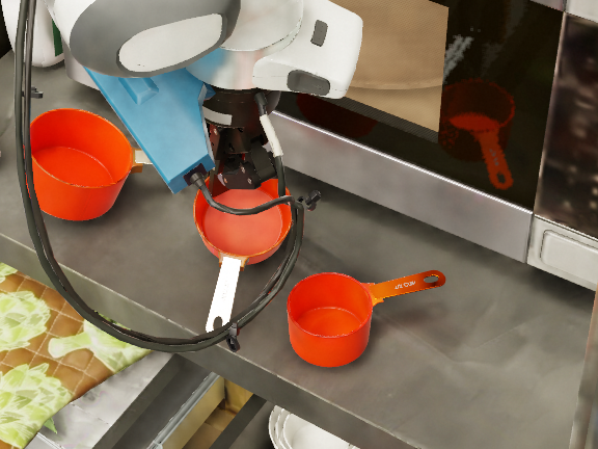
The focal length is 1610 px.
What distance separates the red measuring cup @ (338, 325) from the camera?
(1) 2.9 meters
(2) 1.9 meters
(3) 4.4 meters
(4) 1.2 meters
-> (4) 1.2 meters
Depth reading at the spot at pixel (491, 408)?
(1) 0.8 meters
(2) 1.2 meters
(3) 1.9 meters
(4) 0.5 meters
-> (2) 1.2 meters
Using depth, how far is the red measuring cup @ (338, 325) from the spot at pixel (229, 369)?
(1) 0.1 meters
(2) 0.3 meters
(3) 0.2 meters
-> (1) 0.1 meters
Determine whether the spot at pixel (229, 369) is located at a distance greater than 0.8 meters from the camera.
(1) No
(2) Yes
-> (2) Yes
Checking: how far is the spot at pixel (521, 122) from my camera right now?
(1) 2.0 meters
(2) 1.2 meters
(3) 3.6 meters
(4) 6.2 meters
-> (2) 1.2 meters
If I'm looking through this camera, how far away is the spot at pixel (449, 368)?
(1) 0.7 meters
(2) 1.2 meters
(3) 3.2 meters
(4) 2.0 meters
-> (2) 1.2 meters
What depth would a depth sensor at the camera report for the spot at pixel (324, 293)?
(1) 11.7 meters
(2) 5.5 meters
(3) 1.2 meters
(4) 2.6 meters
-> (3) 1.2 meters
